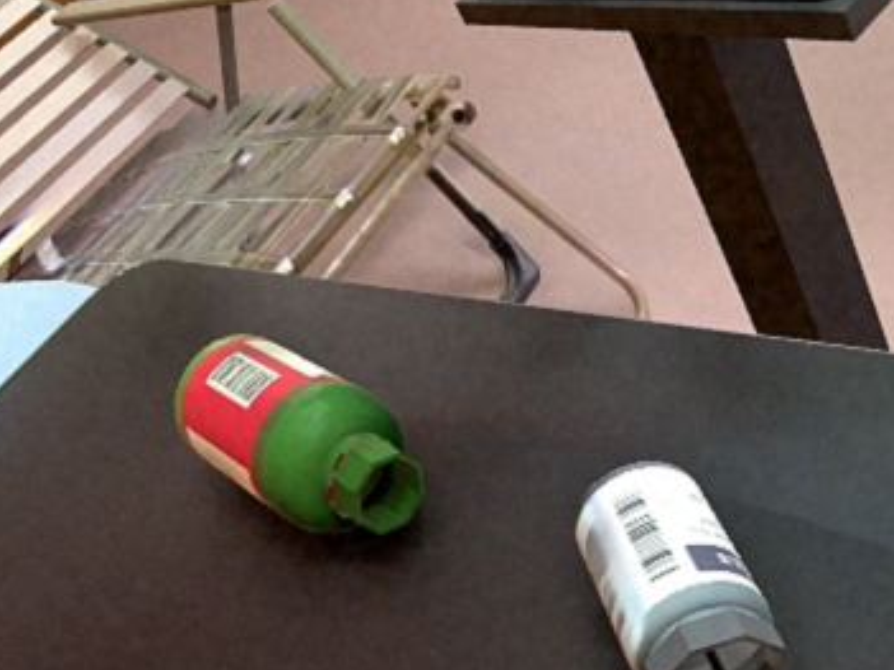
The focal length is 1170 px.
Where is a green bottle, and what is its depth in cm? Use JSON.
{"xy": [283, 408], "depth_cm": 31.1}
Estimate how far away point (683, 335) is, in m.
0.323
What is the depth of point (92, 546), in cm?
37.8
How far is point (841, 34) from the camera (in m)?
0.398
